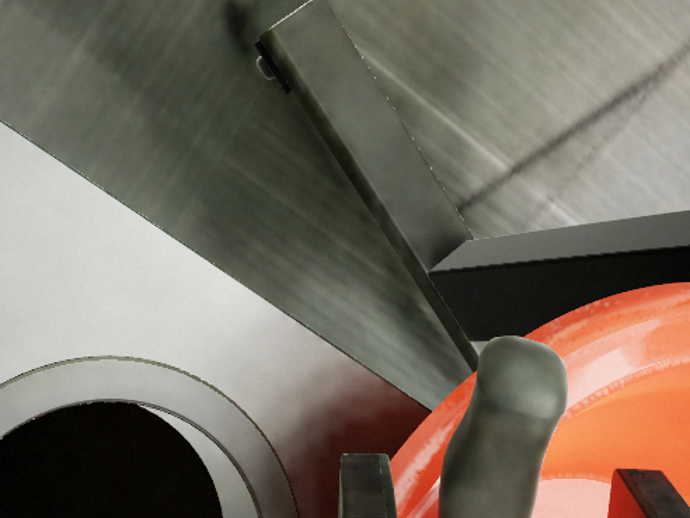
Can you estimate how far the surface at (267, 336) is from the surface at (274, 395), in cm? 1.2 cm
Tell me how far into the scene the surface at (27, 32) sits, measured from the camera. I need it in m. 0.925 m
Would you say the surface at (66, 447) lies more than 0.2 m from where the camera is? Yes
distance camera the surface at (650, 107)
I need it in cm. 120.7 cm
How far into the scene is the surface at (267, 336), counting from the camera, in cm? 23.0 cm
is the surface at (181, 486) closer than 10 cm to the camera No
